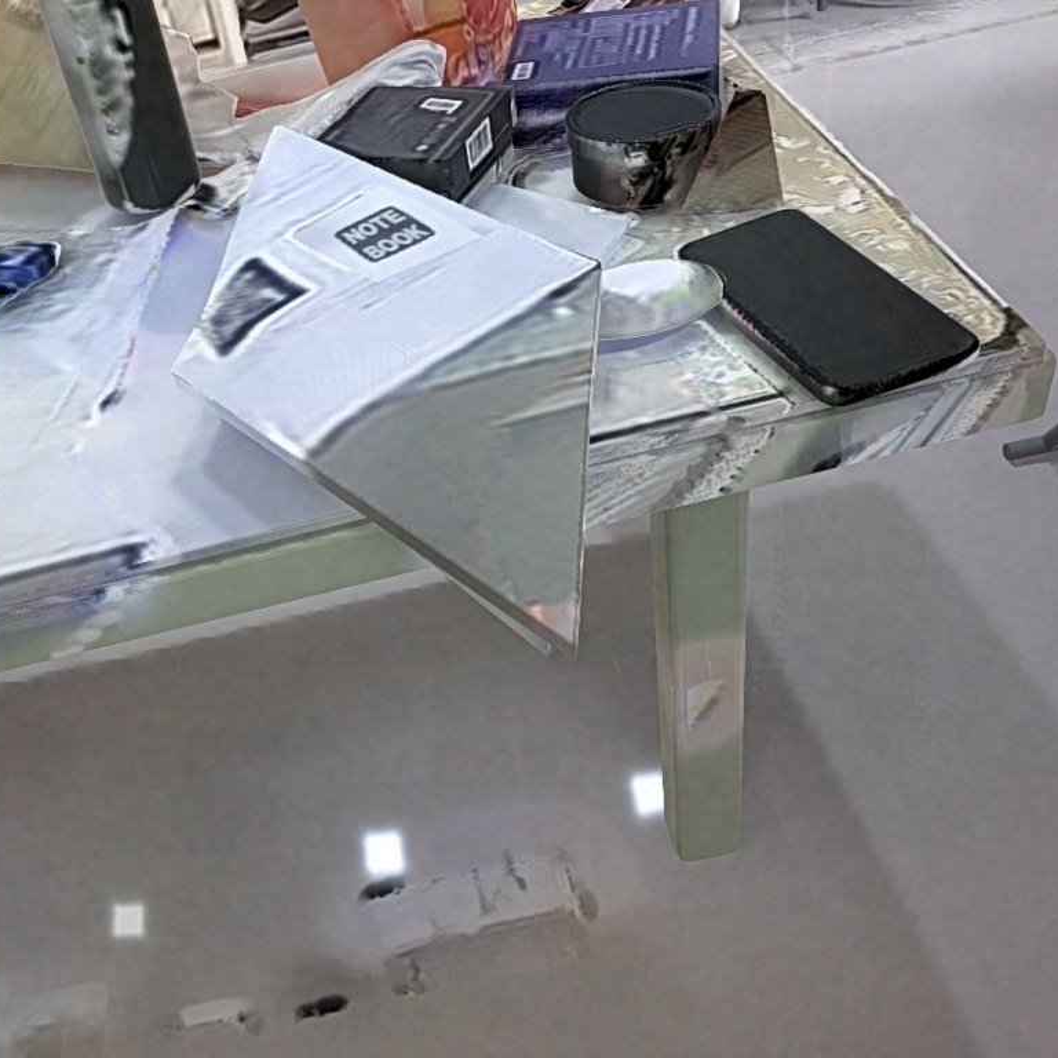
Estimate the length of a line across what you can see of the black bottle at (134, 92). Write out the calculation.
Real size ≈ 7.1 cm
Edges: (76, 112), (174, 79)
Apparent size = √((174 − 76)² + (112 − 79)²) = 103 px
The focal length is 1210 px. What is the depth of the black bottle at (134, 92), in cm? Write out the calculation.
Depth = focal length × real size ÷ apparent size = 1210 × 7.1 ÷ 103 = 83.4 cm
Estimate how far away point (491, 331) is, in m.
0.605
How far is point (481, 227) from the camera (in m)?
0.680
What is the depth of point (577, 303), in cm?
61.1
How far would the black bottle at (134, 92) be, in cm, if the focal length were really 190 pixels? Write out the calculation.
Depth = focal length × real size ÷ apparent size = 190 × 7.1 ÷ 103 = 13.1 cm
